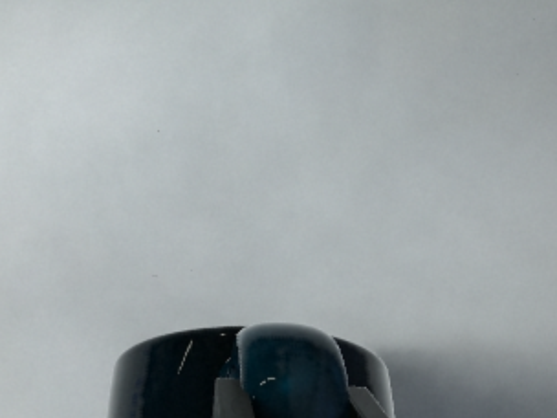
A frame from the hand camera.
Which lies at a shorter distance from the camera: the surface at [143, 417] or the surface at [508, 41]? The surface at [143, 417].
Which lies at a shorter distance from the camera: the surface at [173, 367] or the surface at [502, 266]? The surface at [173, 367].
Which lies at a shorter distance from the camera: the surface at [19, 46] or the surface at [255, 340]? The surface at [255, 340].
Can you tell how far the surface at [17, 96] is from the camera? Approx. 29.4 centimeters.
